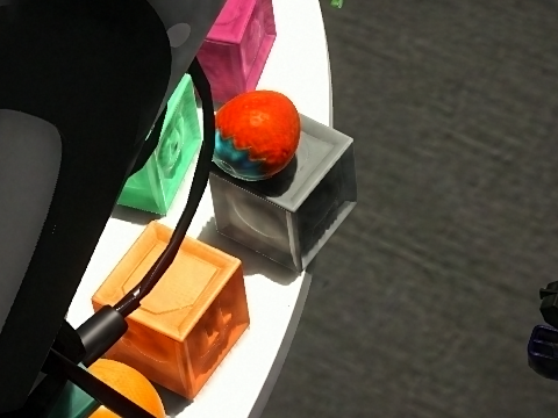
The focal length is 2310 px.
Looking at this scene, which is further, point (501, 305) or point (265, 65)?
point (501, 305)

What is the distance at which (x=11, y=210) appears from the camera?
1.873 ft

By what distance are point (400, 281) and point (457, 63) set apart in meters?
0.26

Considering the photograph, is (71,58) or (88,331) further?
(88,331)

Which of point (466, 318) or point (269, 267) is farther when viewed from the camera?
point (466, 318)

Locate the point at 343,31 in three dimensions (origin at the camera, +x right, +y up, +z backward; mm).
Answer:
(63, 174, -2260)

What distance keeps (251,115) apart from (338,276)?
973mm

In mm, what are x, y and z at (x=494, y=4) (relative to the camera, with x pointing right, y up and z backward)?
(212, 202, -2266)

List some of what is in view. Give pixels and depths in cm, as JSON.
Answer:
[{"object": "small red toy", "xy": [273, 130], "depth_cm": 111.7}]

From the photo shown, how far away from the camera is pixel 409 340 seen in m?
2.03

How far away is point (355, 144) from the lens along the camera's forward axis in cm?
217.4

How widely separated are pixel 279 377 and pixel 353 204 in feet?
2.76

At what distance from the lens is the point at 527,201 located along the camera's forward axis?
2117mm

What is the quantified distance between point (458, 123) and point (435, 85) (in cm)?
5.3

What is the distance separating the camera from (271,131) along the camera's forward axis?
111.7cm

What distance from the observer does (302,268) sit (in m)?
1.17

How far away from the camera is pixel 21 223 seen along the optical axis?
57.4 centimetres

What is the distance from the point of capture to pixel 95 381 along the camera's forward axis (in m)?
0.64
